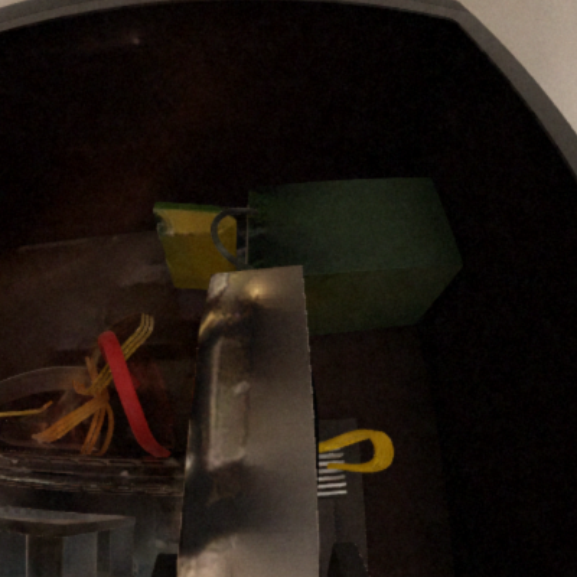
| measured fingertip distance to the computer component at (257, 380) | 62 mm |
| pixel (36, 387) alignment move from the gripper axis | left: 123 mm / up: 14 mm |
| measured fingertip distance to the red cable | 80 mm |
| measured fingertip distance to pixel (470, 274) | 170 mm |
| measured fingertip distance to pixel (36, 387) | 172 mm |
